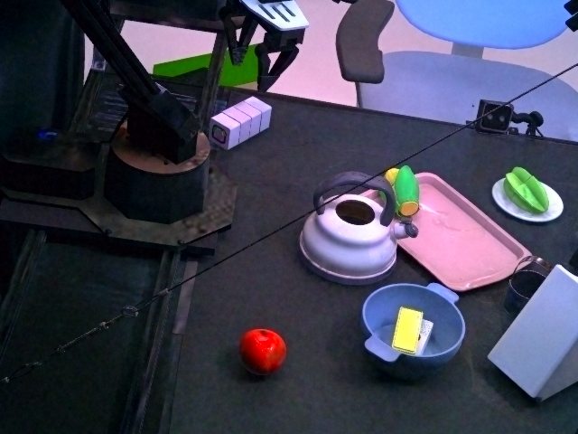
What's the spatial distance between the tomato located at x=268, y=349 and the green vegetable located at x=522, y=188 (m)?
0.50
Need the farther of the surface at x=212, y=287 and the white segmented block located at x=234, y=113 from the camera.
white segmented block located at x=234, y=113
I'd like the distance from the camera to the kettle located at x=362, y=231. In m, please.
1.44
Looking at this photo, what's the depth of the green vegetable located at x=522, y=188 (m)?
1.61
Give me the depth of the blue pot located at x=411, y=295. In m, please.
1.40
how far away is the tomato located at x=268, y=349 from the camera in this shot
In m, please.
1.29
